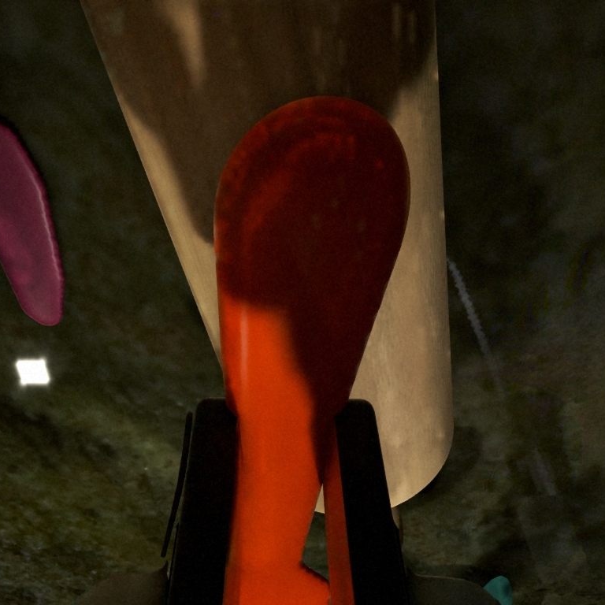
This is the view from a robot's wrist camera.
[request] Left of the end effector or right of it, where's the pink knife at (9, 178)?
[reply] left
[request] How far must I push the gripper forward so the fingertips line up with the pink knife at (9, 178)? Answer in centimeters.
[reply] 9.2 cm
